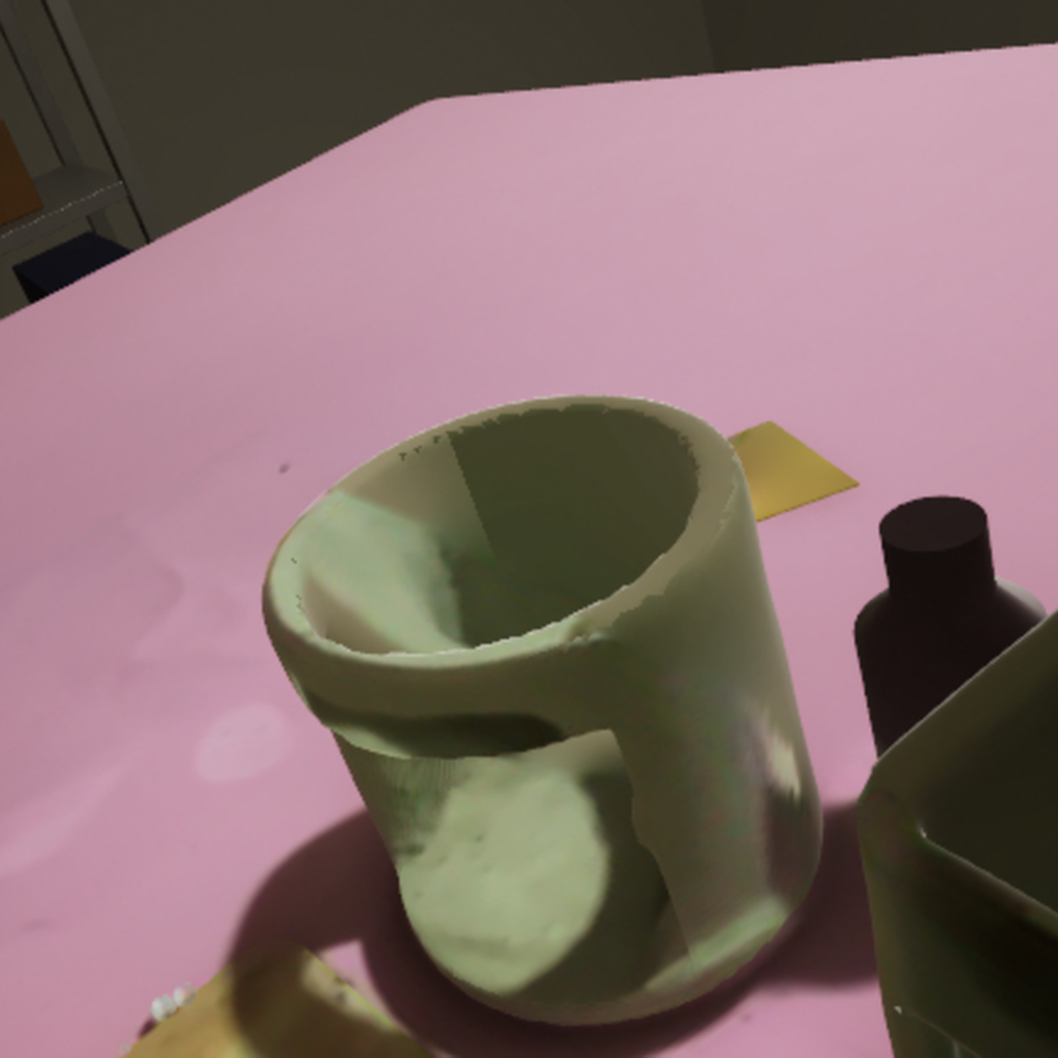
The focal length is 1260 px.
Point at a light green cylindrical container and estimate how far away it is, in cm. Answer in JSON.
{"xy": [544, 637], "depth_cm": 16.5}
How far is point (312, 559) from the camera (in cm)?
21.3
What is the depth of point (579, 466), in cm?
22.7
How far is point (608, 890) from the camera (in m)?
0.21
